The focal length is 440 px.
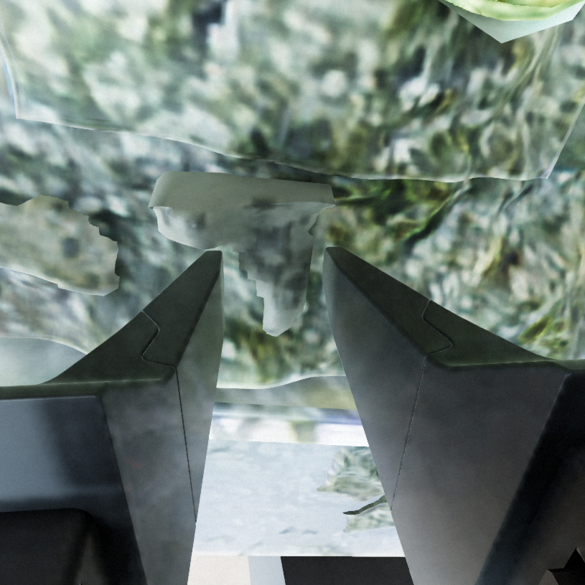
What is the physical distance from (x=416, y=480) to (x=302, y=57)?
7.9 cm

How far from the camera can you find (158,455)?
56mm

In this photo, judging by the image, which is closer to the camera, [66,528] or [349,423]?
[66,528]

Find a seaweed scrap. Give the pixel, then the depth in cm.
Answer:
(63, 261), 10.4 cm

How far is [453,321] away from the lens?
7.5 cm

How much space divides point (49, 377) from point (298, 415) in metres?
0.077

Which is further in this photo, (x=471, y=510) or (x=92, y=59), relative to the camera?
(x=92, y=59)

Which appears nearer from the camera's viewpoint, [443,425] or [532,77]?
[443,425]

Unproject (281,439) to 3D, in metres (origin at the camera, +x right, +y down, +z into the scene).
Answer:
(-0.004, 0.046, 0.148)

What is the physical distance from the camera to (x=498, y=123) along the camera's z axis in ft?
0.376

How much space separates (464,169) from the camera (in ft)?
0.369

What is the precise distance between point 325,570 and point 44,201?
15.50 inches

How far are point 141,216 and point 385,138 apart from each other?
0.218ft

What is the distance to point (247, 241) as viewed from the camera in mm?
104

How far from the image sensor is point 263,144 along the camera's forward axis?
9.9 cm

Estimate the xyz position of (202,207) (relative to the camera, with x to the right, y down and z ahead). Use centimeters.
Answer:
(-1.8, -1.7, 8.3)

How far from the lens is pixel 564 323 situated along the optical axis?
0.496ft

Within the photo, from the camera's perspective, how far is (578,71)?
0.113 metres
